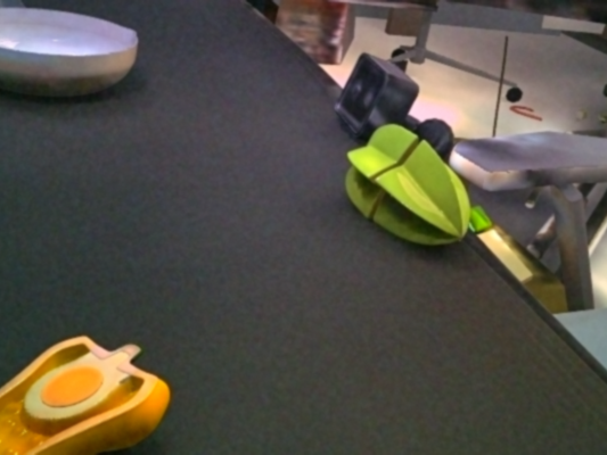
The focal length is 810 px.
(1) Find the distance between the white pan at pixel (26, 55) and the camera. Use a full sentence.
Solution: Looking through the camera, the white pan at pixel (26, 55) is about 471 mm away.
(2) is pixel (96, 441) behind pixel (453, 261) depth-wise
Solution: no
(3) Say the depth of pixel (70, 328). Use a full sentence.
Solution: In this image, the depth of pixel (70, 328) is roughly 299 mm.
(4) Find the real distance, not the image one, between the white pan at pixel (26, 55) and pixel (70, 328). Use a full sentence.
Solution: The 3D distance between the white pan at pixel (26, 55) and pixel (70, 328) comes to 232 mm.
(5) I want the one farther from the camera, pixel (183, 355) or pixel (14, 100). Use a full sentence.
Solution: In this photo, of pixel (183, 355) and pixel (14, 100), the more distant one is pixel (14, 100).
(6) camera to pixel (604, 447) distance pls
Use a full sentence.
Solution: The camera's distance to pixel (604, 447) comes out to 287 mm.
